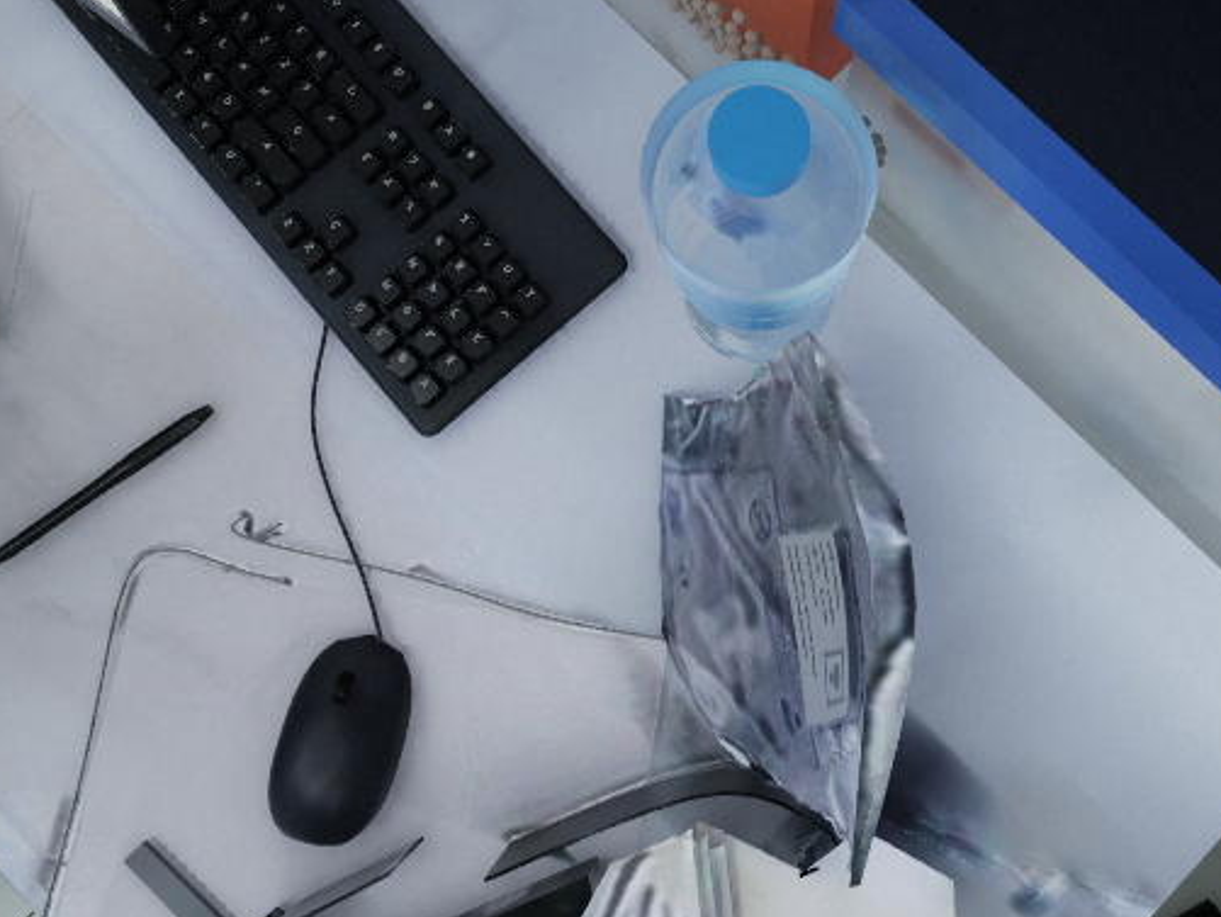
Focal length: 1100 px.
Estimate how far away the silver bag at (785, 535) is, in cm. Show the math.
Physical size ≈ 20.8 cm
Edges: (778, 353), (796, 799)
Size in the image = √((796 − 778)² + (799 − 353)²) = 446 px
Distance = focal length × physical size ÷ size in the image = 1100 × 20.8 ÷ 446 = 51.3 cm
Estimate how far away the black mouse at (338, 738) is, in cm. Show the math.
Physical size ≈ 6.2 cm
Edges: (282, 722), (400, 756)
Size in the image = √((400 − 282)² + (756 − 722)²) = 123 px
Distance = focal length × physical size ÷ size in the image = 1100 × 6.2 ÷ 123 = 55.4 cm
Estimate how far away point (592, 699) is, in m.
0.582
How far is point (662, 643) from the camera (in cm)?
58.5
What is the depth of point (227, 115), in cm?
60.4
